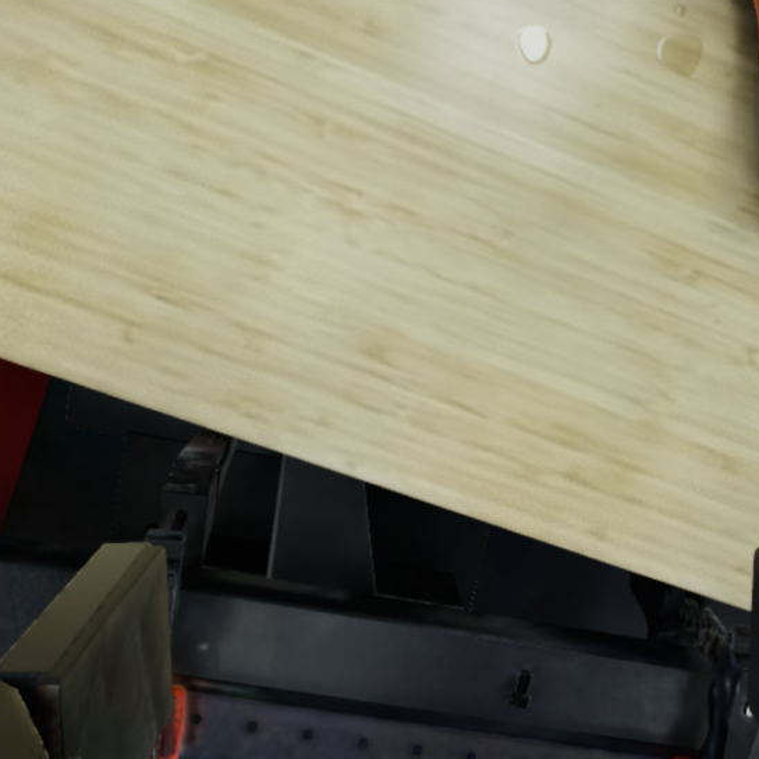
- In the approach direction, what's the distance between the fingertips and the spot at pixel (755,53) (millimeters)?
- 277 mm
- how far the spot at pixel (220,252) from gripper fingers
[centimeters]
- 28.0 cm
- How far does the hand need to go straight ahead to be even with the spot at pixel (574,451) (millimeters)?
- 288 mm
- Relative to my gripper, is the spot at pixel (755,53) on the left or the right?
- right
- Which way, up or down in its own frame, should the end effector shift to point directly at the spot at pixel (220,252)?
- up
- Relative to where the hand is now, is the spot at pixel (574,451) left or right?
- right
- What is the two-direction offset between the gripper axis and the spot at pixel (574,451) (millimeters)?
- right by 63 mm / down by 52 mm
